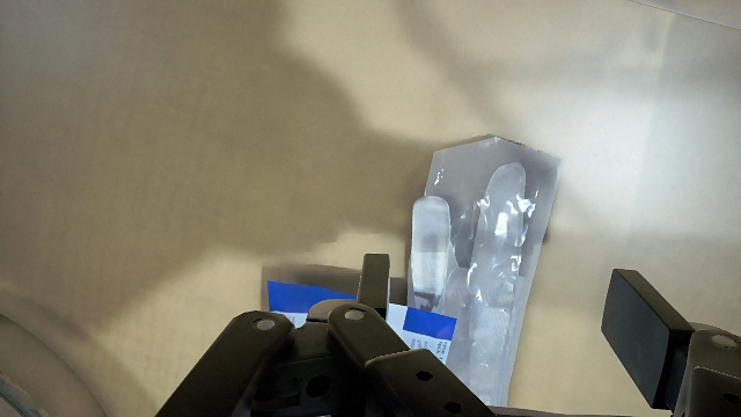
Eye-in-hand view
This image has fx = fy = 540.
Pixel (4,380) relative to the end effector axis, up/down, as seen from the wrist camera?
A. up: 1.9 inches B. down: 1.9 inches
Answer: B
does the gripper need to shift right to line up with pixel (170,261)
A. Yes B. No
Answer: B
how much do i slide the jaws over and up or down so they're lined up on pixel (448,322)
A. left: 0.4 inches; up: 0.9 inches B. left: 0.4 inches; down: 0.9 inches
Answer: B
How far ahead along the tool axis is pixel (170,261) from the TCP?
A. 2.3 inches B. 1.5 inches
Answer: B
Estimate the left/right move needed to align the gripper with pixel (4,380).
A. right: 6.9 inches B. left: 6.9 inches
Answer: B
Tell me how far into the scene pixel (4,380) sits, measured from the camera.
A. 4.6 inches B. 7.8 inches
Answer: B
